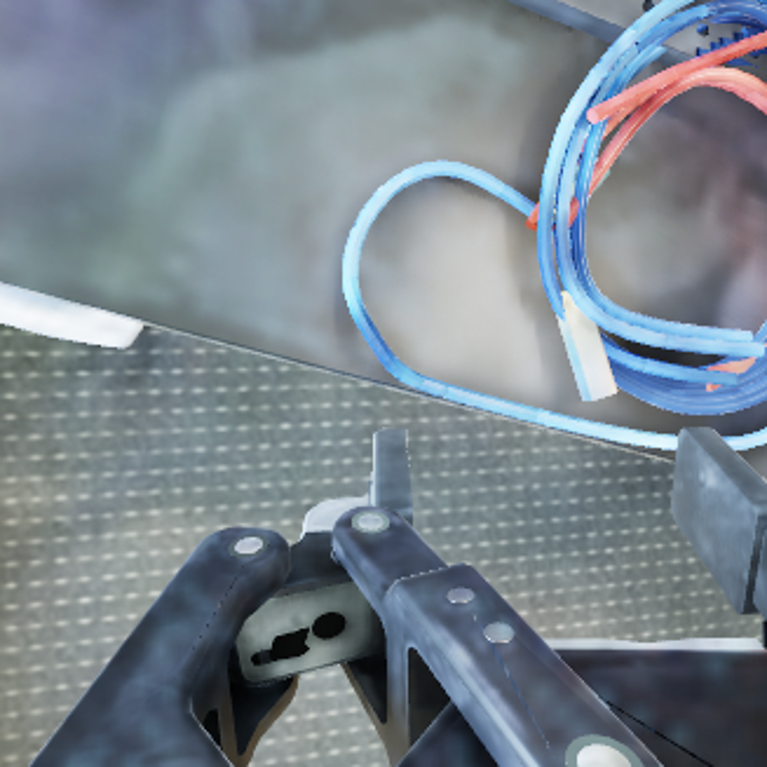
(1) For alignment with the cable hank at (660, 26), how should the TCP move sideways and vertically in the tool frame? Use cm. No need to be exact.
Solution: right: 7, up: 10
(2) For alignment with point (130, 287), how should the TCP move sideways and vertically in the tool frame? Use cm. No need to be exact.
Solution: left: 12, up: 1
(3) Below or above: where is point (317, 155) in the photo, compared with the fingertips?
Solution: above
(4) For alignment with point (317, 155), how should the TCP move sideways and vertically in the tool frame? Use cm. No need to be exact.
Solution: left: 6, up: 6
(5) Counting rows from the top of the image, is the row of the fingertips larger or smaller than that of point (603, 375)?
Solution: larger
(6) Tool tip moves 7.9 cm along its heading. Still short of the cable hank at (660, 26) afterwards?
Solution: yes
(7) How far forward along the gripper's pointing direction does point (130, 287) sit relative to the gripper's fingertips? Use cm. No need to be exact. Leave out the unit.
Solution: 11
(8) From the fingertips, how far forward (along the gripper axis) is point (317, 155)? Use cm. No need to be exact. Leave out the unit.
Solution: 14
